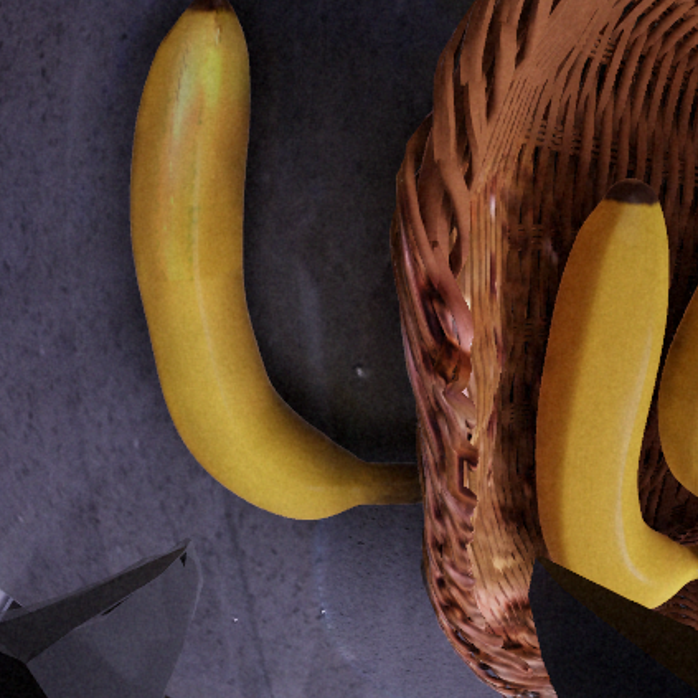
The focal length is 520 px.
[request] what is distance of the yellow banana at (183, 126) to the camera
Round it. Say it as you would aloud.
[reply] Thirteen centimetres.
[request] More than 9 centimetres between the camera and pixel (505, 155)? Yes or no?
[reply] Yes.
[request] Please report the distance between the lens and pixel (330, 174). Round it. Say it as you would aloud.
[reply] Seventeen centimetres.
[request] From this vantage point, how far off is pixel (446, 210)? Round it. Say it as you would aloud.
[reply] Nine centimetres.
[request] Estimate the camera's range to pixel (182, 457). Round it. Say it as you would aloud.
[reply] Twenty-three centimetres.
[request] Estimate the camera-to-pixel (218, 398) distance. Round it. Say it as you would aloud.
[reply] Seventeen centimetres.
